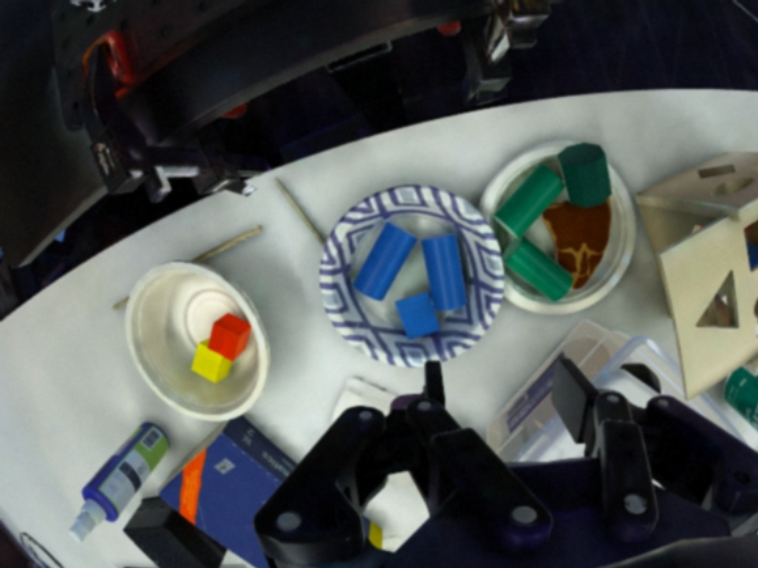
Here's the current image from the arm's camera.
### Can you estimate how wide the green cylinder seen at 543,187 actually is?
3 centimeters

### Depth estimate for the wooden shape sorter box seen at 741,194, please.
20 centimeters

